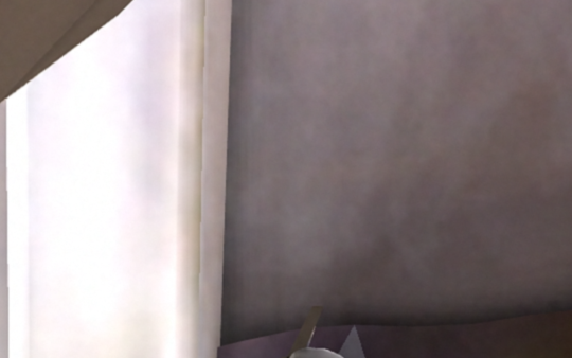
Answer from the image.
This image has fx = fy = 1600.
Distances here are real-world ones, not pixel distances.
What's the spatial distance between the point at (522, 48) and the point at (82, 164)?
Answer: 0.050 m.
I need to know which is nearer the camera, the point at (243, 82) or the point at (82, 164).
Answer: The point at (82, 164).
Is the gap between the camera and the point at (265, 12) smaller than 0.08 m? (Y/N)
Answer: N.
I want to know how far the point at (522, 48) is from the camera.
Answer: 0.157 m.
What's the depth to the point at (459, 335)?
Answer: 0.147 m.
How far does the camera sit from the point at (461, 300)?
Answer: 0.160 m.
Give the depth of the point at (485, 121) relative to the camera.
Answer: 0.158 m.
